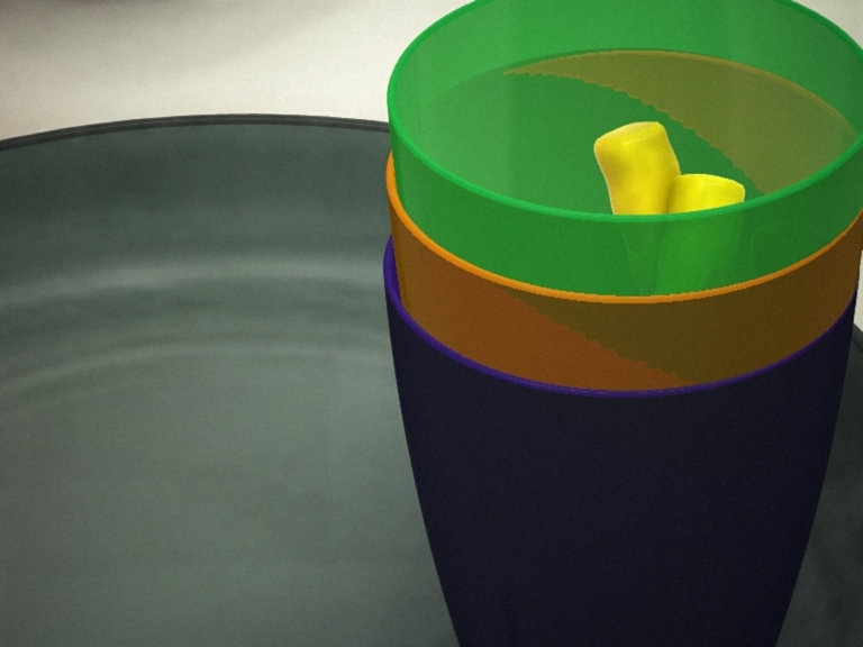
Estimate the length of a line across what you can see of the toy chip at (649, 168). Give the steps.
Actual size ≈ 1.2 cm
Opposite edges: (606, 181), (676, 160)
Size in pixels = sqrt((676 - 606)^2 + (181 - 160)^2) = 73 px
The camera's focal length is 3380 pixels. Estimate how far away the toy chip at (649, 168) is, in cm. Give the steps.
Depth = focal length * actual size / size in pixels = 3380 * 1.2 / 73 = 55.6 cm
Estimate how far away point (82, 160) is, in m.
0.684
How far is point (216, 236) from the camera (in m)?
0.691
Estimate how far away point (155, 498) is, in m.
0.635
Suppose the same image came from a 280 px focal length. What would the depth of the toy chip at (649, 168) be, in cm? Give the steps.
Depth = focal length * actual size / size in pixels = 280 * 1.2 / 73 = 4.6 cm
